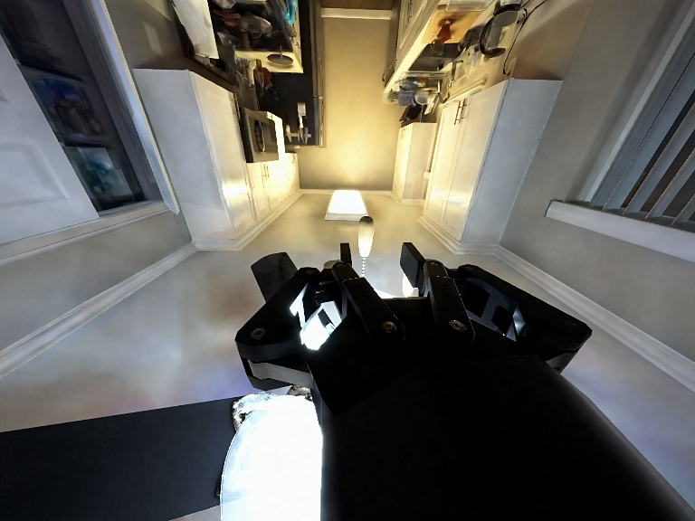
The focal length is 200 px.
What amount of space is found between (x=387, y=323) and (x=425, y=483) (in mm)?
46

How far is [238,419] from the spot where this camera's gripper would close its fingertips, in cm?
36.9

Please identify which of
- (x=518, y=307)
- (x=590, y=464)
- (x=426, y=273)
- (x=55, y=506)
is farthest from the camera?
(x=55, y=506)

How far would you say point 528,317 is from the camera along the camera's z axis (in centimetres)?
8.5

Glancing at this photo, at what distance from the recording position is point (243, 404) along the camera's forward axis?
0.347 metres

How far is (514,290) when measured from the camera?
0.333 feet

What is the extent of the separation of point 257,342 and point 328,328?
45.6 cm

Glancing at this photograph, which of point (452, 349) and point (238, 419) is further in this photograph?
point (238, 419)

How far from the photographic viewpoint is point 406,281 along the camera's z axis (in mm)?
247

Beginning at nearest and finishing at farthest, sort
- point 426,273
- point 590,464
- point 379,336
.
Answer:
point 590,464 → point 379,336 → point 426,273

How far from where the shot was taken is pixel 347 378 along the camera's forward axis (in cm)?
6.4

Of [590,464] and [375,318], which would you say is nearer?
[590,464]

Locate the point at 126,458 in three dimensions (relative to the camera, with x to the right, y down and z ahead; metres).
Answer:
(-0.316, 0.282, 0.291)

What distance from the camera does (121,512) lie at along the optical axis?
256mm

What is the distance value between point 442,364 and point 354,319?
50 mm

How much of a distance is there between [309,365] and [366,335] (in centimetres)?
2.4

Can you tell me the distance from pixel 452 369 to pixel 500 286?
88 millimetres

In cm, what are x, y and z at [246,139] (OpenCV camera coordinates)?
(-82.3, -98.5, 166.2)

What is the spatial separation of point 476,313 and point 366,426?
0.348 ft

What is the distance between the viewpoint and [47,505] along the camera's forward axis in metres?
0.254

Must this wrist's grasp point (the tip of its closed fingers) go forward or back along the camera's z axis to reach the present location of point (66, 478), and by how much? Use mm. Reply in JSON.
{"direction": "forward", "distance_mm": 99}

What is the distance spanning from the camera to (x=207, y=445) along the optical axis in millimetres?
311

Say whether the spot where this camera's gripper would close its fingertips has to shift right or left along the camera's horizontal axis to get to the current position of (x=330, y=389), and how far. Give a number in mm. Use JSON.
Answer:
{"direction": "left", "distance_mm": 28}

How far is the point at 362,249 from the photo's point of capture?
21.1 cm

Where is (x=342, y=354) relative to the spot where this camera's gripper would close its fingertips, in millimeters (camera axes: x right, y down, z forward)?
(-25, 40, -99)

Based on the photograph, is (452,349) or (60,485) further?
(60,485)

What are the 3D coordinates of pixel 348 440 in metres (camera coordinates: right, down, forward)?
(0.000, 0.036, 0.041)
